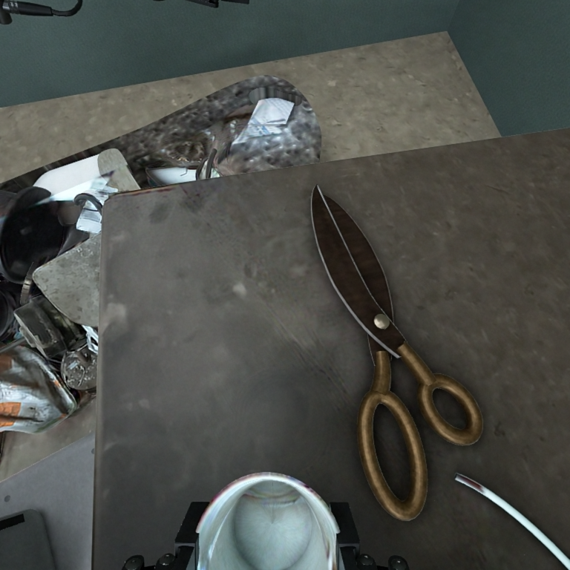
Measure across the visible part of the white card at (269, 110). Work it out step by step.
Actual size ~ 11.3 cm
Edge pixels: (253, 110), (290, 110)
Apparent size = 290 - 253 = 37 px
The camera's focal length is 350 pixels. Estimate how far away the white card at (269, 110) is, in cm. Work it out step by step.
Depth = focal length * actual size / apparent size = 350 * 11.3 / 37 = 106.9 cm
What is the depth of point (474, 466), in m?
0.25
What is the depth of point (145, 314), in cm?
29.7
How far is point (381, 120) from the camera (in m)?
1.40
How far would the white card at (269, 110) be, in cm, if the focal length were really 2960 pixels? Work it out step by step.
Depth = focal length * actual size / apparent size = 2960 * 11.3 / 37 = 904.0 cm
